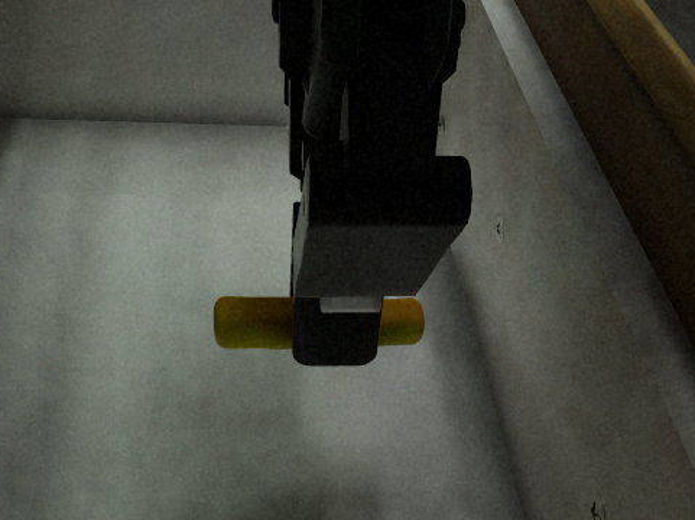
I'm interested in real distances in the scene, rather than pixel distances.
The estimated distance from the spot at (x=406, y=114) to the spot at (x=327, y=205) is 0.02 meters.
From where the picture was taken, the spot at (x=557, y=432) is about 0.24 meters away.
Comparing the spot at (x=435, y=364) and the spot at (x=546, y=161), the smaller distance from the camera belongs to the spot at (x=546, y=161).
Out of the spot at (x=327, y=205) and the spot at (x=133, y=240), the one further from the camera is the spot at (x=133, y=240).
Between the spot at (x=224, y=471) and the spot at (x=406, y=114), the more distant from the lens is the spot at (x=224, y=471).
